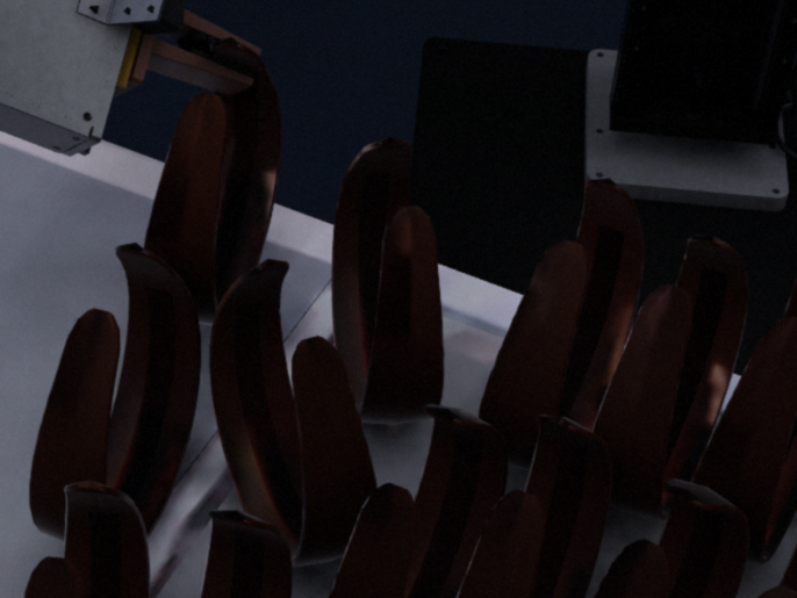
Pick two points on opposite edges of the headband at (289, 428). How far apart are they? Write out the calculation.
True span ≈ 14.2 cm
Endpoints: (243, 274), (329, 561)
Span in pixels = √((329 - 243)² + (561 - 274)²) = 300 px
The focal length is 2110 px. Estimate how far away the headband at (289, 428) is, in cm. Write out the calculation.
Distance = focal length × true span / span in pixels = 2110 × 14.2 / 300 = 99.9 cm
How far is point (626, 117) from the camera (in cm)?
178.6
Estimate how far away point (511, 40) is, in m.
2.59
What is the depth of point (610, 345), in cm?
111.6
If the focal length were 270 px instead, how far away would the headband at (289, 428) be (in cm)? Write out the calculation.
Distance = focal length × true span / span in pixels = 270 × 14.2 / 300 = 12.8 cm
